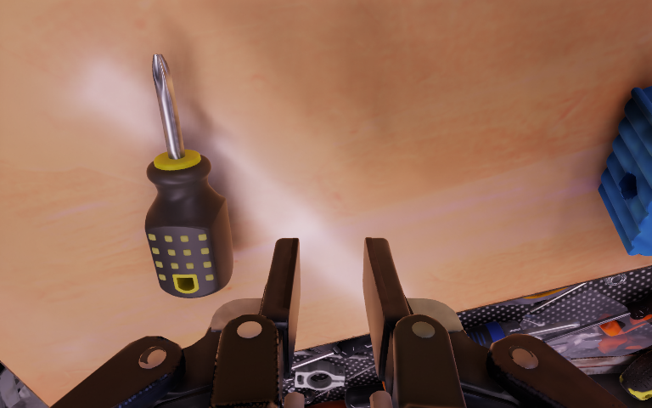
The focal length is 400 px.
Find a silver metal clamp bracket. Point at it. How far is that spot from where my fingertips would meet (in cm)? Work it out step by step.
Where the fingertips would meet: at (331, 260), depth ~ 13.0 cm
Silver metal clamp bracket: at (338, 374), depth ~ 40.3 cm
Forward = object depth - fingertip depth = 40.3 - 13.0 = 27.3 cm
Right of the fingertips ~ 1.0 cm
Down from the fingertips ~ 15.3 cm
Distance = sqrt(forward**2 + right**2 + down**2) = sqrt(27.3**2 + 1.0**2 + 15.3**2) = 31.3 cm
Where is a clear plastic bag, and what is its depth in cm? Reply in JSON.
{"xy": [630, 337], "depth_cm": 36.7}
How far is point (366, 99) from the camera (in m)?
0.159
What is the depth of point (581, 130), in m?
0.164
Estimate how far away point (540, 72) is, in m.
0.153
